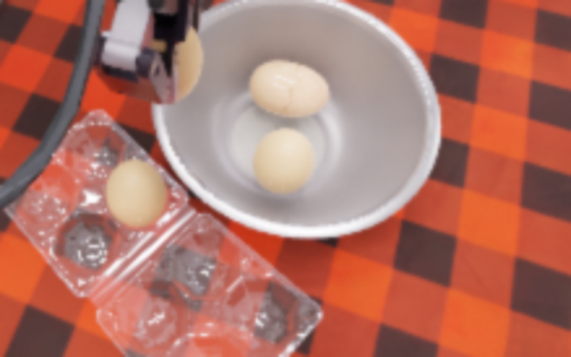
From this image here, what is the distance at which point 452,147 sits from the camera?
491 millimetres

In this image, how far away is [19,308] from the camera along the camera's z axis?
14.98 inches

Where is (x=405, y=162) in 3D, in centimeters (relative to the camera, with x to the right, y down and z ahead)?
(7.7, -1.4, 41.1)

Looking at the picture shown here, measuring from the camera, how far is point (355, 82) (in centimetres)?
46.5

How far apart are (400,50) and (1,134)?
324mm

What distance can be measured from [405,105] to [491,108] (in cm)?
11.3

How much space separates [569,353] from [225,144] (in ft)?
0.891

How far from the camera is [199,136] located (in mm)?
438

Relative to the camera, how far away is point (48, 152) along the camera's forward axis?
146 millimetres

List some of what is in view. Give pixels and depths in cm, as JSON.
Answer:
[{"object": "clear plastic egg carton", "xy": [168, 324], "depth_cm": 38.8}]

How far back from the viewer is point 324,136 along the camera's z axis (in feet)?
1.552

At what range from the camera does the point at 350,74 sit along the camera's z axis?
1.525ft

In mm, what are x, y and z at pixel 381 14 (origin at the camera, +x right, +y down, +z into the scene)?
(84, -154, 531)

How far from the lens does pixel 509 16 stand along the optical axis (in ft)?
1.808
